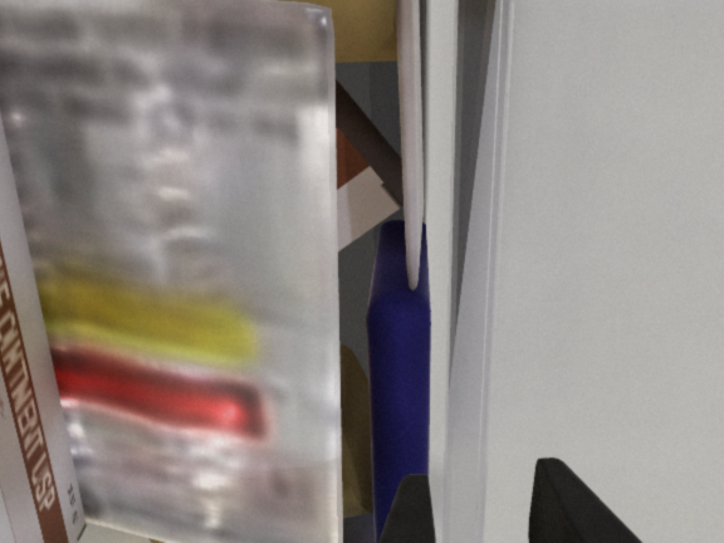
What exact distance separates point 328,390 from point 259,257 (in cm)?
2.2

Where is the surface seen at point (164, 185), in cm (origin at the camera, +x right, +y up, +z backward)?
(-2.6, 1.2, -10.8)

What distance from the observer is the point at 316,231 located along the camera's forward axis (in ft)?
0.339

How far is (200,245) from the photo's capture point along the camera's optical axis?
0.362 feet

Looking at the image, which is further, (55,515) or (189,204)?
(55,515)

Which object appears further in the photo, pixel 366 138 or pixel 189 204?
pixel 366 138

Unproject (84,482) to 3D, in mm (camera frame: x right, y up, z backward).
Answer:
(-49, -37, -142)

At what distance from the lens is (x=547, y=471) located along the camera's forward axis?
0.096 meters

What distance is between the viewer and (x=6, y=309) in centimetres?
11.4

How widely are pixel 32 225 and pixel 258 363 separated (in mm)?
39

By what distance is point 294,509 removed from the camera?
0.128 metres

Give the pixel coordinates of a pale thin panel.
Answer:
(407, 106)

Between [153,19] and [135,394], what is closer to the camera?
[153,19]

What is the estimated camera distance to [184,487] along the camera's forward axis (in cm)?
13.4

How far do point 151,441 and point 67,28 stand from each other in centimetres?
6.6

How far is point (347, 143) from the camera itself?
14.3 cm

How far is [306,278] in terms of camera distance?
0.107 m
